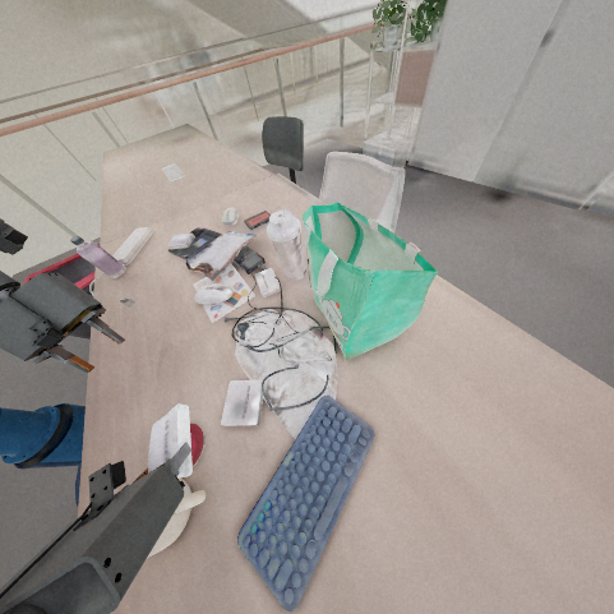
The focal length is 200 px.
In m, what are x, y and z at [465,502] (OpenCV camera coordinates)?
(0.255, 0.312, 0.332)

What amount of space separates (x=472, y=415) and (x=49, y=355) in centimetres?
79.7

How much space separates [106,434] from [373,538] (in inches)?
23.43

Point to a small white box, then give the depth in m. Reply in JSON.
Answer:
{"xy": [264, 284], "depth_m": 0.640}

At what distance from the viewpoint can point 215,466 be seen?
406 millimetres

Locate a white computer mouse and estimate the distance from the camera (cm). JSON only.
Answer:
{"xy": [222, 292], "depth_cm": 63.0}

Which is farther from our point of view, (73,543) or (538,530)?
(538,530)

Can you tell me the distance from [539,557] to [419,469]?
6.34 inches

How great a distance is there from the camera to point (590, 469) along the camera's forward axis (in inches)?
13.11

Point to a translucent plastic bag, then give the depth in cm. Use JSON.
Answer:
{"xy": [282, 389], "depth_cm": 46.6}

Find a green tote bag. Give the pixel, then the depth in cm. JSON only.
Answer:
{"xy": [360, 252], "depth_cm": 53.4}

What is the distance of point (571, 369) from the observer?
411mm

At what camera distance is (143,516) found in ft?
0.615

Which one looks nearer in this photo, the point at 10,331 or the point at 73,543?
the point at 73,543

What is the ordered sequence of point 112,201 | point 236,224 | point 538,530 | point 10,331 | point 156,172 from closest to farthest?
point 538,530, point 10,331, point 236,224, point 112,201, point 156,172

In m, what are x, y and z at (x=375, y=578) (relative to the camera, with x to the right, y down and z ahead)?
(0.101, 0.396, 0.303)

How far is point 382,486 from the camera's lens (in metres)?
0.356

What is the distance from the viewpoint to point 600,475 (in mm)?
328

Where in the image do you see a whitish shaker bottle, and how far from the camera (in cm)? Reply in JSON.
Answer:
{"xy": [290, 257], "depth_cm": 56.6}

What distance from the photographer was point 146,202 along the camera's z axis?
119.4 centimetres

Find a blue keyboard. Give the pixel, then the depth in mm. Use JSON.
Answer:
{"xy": [307, 522], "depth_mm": 336}

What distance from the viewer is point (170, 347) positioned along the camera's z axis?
57.9cm

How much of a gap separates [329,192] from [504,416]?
0.960 meters
